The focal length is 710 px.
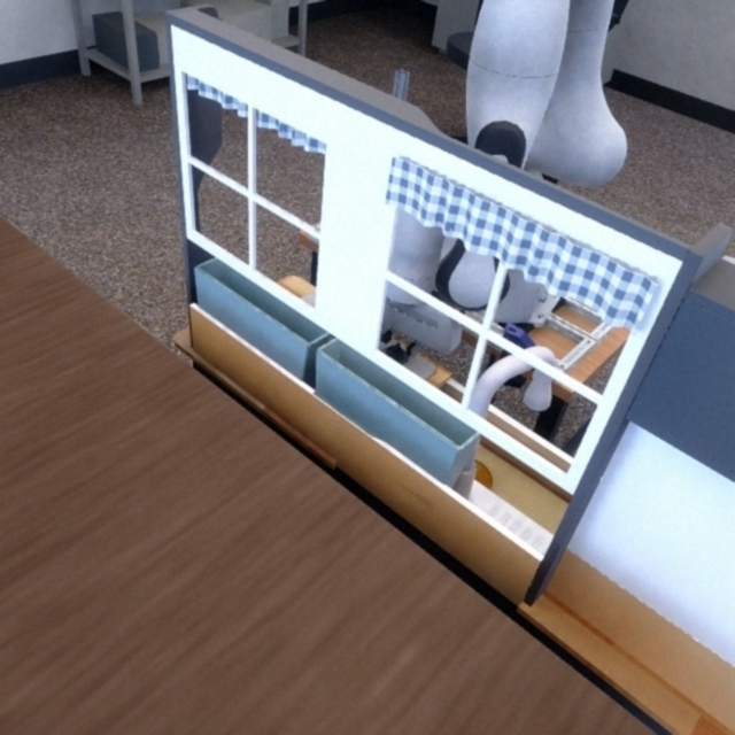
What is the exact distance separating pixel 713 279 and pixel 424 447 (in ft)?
1.36

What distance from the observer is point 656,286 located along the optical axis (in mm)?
576

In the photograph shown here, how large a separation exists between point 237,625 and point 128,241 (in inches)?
74.81

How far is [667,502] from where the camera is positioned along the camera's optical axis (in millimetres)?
722

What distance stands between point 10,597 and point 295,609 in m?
0.27

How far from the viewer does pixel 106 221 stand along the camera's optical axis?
2418 mm

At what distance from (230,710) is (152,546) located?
192mm

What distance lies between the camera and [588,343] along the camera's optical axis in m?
1.29

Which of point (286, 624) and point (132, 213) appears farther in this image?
point (132, 213)

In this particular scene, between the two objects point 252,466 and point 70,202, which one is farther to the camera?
point 70,202

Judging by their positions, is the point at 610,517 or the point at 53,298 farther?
the point at 53,298

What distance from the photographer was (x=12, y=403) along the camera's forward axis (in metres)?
0.86

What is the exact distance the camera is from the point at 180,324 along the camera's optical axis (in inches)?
80.96

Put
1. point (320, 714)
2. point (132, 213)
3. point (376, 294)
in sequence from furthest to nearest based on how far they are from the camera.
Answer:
point (132, 213), point (376, 294), point (320, 714)

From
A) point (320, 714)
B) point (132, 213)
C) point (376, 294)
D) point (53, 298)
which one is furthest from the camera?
point (132, 213)

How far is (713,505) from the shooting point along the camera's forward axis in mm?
687

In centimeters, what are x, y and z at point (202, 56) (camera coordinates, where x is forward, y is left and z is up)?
(83.8, 19.4, 36.5)

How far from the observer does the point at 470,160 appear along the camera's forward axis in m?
0.65

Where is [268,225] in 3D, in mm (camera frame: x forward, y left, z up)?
(2503, 348, 497)

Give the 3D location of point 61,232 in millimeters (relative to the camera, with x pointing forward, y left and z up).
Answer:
(2340, 1003, 442)

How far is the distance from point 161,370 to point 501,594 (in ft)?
1.74

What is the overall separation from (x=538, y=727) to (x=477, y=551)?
0.934ft

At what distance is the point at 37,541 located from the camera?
72.9cm
